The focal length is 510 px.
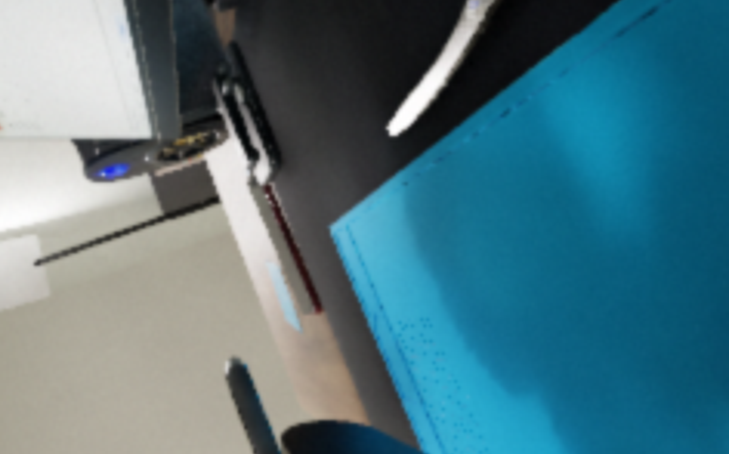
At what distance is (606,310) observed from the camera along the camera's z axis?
0.168 meters

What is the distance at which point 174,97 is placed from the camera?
0.305 metres

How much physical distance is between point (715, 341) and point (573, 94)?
6.4 centimetres

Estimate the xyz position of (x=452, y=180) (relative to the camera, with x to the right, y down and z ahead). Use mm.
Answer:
(27, -18, 210)

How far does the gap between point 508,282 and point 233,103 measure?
30.6 cm

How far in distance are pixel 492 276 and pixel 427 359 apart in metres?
0.102

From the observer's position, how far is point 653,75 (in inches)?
5.08

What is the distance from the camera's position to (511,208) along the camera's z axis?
0.612 feet

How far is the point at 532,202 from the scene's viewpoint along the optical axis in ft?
0.579

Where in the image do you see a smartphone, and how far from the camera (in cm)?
(304, 285), 49.0 cm

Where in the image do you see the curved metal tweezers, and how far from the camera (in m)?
(489, 1), 0.154 m

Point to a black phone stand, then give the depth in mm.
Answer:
(245,137), 427 mm

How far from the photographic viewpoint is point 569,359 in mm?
191

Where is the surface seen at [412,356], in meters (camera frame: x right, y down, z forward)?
(0.019, 0.074, 0.316)

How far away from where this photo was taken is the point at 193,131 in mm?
493

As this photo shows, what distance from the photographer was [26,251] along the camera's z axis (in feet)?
3.811
